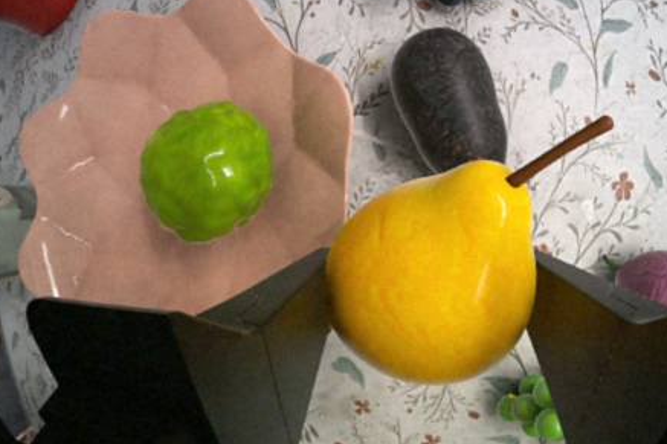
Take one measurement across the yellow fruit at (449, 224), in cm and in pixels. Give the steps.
True span ≈ 3.9 cm
Edge pixels: (380, 194), (535, 262)
Span in pixels = √((535 − 380)² + (262 − 194)²) = 169 px
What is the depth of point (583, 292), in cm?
7.2
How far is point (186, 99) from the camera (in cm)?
23.0
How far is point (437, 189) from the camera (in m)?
0.080
